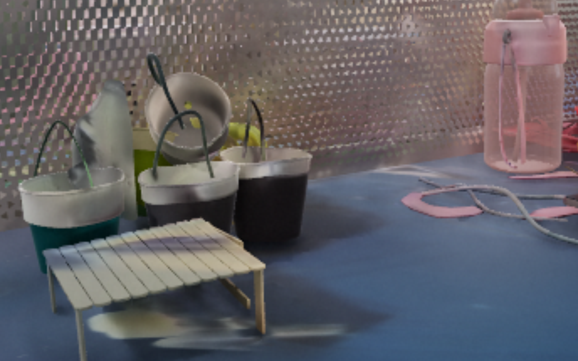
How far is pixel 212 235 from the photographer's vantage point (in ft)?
1.639

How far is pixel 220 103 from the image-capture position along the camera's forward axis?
62.5 centimetres

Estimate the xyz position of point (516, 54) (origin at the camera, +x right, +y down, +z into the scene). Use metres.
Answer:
(0.239, -0.132, 0.783)

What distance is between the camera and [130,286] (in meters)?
0.420

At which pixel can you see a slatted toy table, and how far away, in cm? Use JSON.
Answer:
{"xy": [120, 274], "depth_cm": 43.9}

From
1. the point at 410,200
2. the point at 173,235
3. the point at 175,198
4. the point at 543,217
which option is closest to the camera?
the point at 173,235

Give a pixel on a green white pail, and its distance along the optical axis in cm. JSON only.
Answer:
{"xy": [76, 219], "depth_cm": 51.8}

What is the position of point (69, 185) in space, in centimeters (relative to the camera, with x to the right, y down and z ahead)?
(-16.7, 0.4, 57.8)

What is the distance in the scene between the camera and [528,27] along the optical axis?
2.547 feet

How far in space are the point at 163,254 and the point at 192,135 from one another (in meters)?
0.216

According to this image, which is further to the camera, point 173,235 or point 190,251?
point 173,235

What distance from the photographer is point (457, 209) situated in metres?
0.689

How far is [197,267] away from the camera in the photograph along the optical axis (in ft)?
1.452

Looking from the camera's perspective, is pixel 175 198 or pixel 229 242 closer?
pixel 229 242

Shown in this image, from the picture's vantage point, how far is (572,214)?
0.659 meters

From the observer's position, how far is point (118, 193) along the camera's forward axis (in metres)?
0.539

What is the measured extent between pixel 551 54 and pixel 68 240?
52.9cm

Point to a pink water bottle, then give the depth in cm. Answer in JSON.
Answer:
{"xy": [546, 115], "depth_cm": 79.7}

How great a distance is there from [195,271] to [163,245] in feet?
0.182

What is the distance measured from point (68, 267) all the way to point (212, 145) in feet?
0.585
